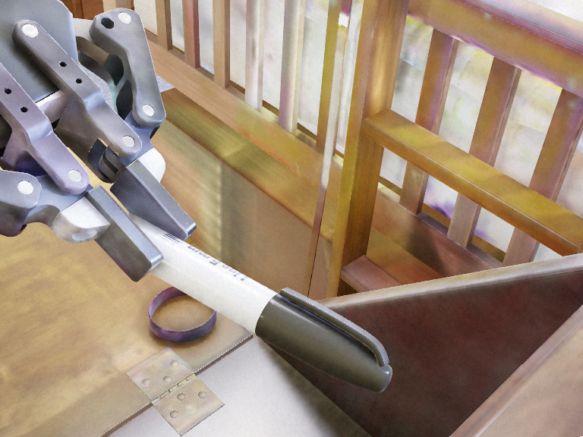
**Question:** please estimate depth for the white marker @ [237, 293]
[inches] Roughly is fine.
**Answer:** 10 inches

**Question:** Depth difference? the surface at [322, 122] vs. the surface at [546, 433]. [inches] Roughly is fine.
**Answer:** 39 inches

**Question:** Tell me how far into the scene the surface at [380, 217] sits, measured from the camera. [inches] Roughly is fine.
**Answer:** 47 inches

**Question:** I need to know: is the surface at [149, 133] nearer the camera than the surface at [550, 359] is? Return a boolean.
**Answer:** false

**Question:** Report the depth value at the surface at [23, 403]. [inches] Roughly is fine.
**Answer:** 20 inches

